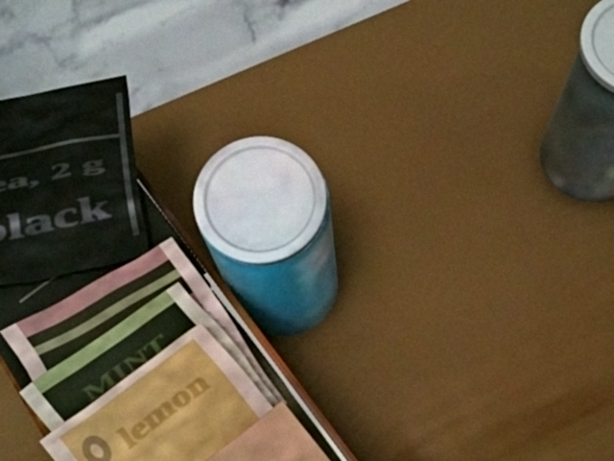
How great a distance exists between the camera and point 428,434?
1.023 feet

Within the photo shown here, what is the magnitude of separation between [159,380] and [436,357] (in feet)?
0.392

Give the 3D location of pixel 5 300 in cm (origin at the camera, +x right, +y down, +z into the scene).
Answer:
(-10.4, 2.4, 27.9)

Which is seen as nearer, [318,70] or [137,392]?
[137,392]

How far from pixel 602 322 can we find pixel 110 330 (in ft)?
0.629

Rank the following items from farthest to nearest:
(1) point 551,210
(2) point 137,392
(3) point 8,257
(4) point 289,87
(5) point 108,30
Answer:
(5) point 108,30 → (4) point 289,87 → (1) point 551,210 → (3) point 8,257 → (2) point 137,392

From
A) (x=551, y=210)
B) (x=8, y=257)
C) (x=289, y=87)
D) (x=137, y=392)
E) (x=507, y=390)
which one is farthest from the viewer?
(x=289, y=87)

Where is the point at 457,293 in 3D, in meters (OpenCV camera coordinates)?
(0.062, 0.026, 0.333)

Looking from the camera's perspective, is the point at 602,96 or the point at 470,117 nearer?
the point at 602,96

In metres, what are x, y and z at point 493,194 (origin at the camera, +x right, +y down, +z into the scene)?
(0.080, -0.016, 0.350)

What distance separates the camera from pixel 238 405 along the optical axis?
0.256m

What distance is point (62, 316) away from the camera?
10.48 inches

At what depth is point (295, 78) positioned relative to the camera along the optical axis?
1.249 feet

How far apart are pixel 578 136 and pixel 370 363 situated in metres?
0.119

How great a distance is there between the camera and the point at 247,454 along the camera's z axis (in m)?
0.249

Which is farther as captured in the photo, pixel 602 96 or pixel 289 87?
pixel 289 87

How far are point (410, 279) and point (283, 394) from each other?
0.088 m

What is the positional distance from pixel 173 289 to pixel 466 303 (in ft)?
0.418

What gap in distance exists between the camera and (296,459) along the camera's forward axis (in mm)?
249

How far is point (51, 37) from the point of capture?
561 mm

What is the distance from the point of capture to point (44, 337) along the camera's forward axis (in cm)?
26.4

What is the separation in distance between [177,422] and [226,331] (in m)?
0.035

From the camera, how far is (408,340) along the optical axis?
1.073 ft
